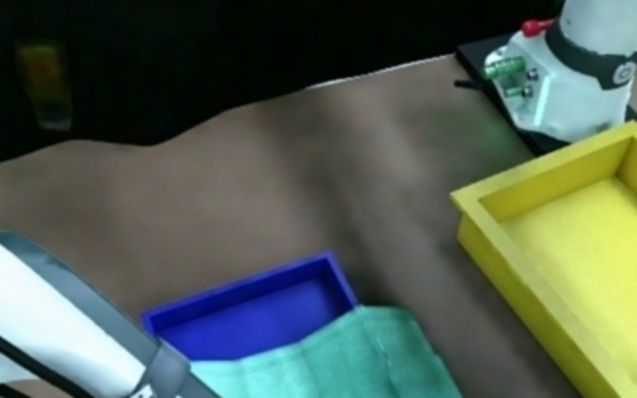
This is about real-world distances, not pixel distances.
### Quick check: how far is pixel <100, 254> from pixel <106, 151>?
0.177 m

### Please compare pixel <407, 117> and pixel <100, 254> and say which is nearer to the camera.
pixel <100, 254>

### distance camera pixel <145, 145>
1.016 m

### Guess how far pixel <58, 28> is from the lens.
0.883 m

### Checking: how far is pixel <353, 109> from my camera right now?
1.073 m

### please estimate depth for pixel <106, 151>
1.010 m

